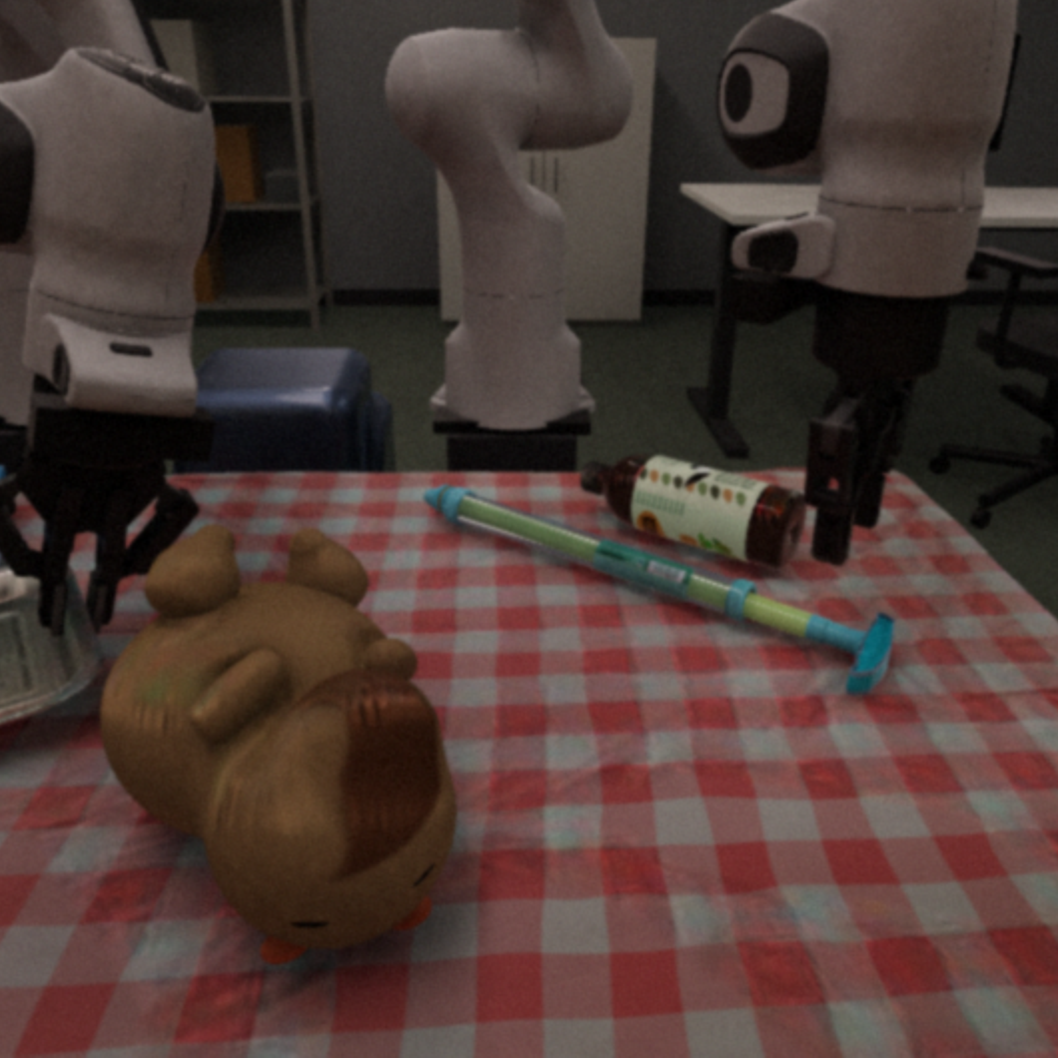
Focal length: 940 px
What's the minimum gripper opening that fits around the dark brown bottle near x=755, y=512? In centimetres, please. 6.3 cm, roughly.
Tell me the actual length of the dark brown bottle near x=755, y=512. In centimetres, please. Best guess, 17.7 cm.
What is the length of the brown plush toy at its widest or tallest, whichever is longer? In centimetres, please. It's 20.7 cm long.
